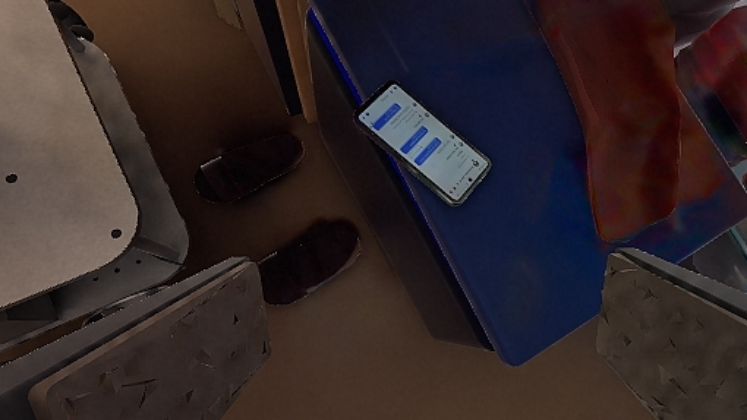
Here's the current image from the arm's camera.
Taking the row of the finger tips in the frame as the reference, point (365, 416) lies below it.
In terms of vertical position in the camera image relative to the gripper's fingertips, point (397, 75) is further up.
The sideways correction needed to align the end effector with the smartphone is 0.9 cm to the left.
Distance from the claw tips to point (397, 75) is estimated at 43.4 cm.
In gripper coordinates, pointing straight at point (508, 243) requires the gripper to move down.
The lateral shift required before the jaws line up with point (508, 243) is 10.1 cm to the right.
